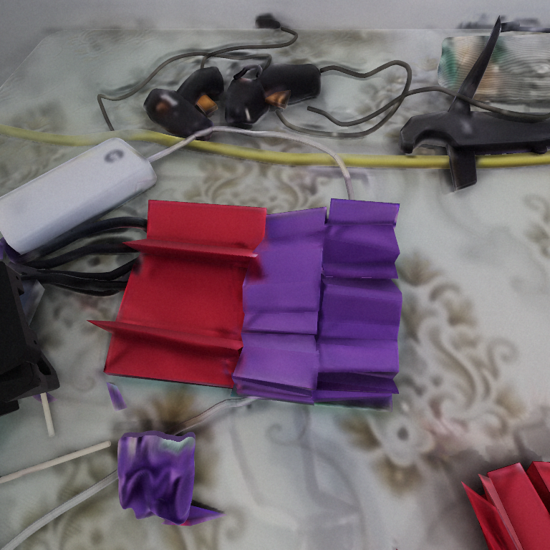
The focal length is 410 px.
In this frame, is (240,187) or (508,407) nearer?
(508,407)

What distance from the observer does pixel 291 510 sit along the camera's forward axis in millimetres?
254

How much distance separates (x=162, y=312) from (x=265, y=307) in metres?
0.086

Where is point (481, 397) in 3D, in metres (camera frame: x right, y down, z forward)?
(0.140, 0.083, 0.276)

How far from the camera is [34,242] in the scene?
0.383 meters

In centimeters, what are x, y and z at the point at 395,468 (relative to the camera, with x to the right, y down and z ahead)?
(7.7, 12.3, 26.0)

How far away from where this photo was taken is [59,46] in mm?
634

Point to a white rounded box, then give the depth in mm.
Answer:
[41,201], 397 mm

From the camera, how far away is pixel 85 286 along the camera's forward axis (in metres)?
0.344

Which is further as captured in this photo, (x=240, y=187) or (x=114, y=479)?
(x=240, y=187)

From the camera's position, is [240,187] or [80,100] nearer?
[240,187]

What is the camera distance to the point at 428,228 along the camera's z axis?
0.357 meters

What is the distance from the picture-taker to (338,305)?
285mm

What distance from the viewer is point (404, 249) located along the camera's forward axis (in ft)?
1.144

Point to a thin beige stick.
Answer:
(103, 446)

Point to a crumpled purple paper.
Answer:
[158, 489]

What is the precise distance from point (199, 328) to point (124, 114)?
345 mm

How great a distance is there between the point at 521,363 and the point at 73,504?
1.046 feet

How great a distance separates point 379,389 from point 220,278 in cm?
14.6

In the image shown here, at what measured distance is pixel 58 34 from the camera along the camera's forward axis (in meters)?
0.659
